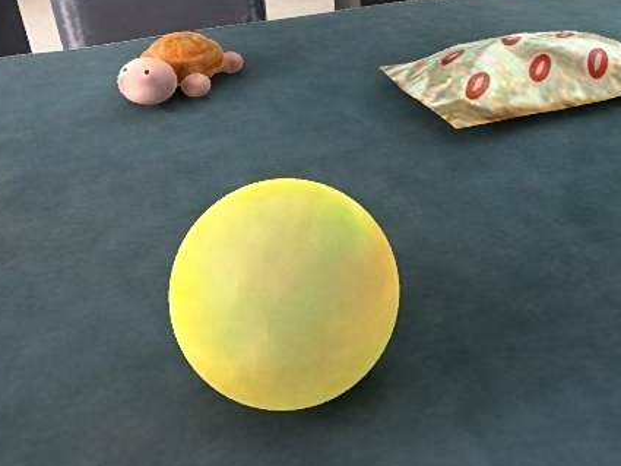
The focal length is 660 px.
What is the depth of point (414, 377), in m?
0.200
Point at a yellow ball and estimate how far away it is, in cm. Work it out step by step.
Location: (292, 289)
Endpoints: (284, 178), (284, 410)
Span in pixels = 410 − 178 = 232 px
Physical span ≈ 6.0 cm
Distance from the camera = focal length × physical span ÷ span in pixels = 660 × 6.0 ÷ 232 = 17.1 cm
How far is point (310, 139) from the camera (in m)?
0.338
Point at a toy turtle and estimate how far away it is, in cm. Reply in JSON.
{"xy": [208, 59], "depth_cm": 39.4}
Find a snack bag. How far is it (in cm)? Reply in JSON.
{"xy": [488, 94], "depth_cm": 34.4}
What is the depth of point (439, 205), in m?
0.282
